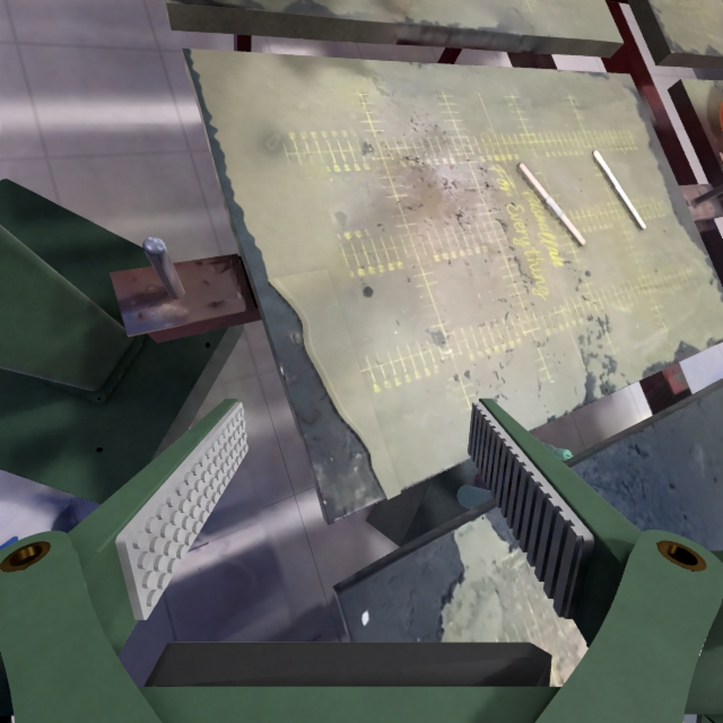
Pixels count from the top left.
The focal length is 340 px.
Input: I need to know: is the wooden stick at (545, 196) nearer the camera than point (275, 180) is?
Output: No
Input: Less than 76 centimeters from the camera: is that where the white wooden slat at (633, 212) is?
Output: Yes
Input: what depth is point (132, 421) at
Measure in cm.
Output: 75.3
Input: Point (8, 2) or point (480, 10), farther from camera?
Output: point (8, 2)
Input: depth of point (337, 166)
Measure in cm.
Output: 32.4
Input: What's the range from the camera to point (115, 55), in cm?
Output: 121.3
Input: What's the distance from my viewpoint to point (629, 369), in cm?
Output: 39.8
